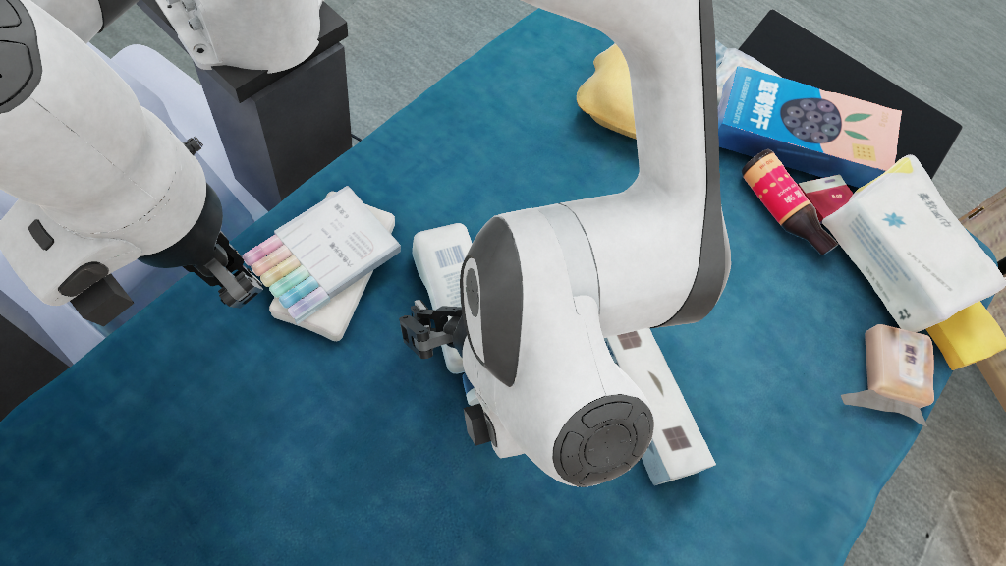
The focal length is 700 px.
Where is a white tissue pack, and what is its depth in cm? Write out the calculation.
Pixel: (914, 229)
Edges: (865, 184), (958, 311)
Size in the image = √((958 − 865)² + (311 − 184)²) = 157 px
Physical size ≈ 17.5 cm
Depth = focal length × physical size / size in the image = 700 × 17.5 / 157 = 78.0 cm
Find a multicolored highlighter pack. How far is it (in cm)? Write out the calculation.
Pixel: (334, 254)
Edges: (269, 289), (373, 215)
Size in the image = √((373 − 269)² + (289 − 215)²) = 128 px
Physical size ≈ 13.5 cm
Depth = focal length × physical size / size in the image = 700 × 13.5 / 128 = 73.8 cm
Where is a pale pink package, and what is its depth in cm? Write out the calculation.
Pixel: (891, 388)
Edges: (884, 411), (906, 330)
Size in the image = √((906 − 884)² + (411 − 330)²) = 84 px
Physical size ≈ 10.1 cm
Depth = focal length × physical size / size in the image = 700 × 10.1 / 84 = 84.2 cm
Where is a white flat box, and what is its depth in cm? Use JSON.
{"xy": [336, 320], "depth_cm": 72.4}
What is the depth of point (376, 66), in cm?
184.6
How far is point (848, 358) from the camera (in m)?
0.818
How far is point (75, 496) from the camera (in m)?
0.639
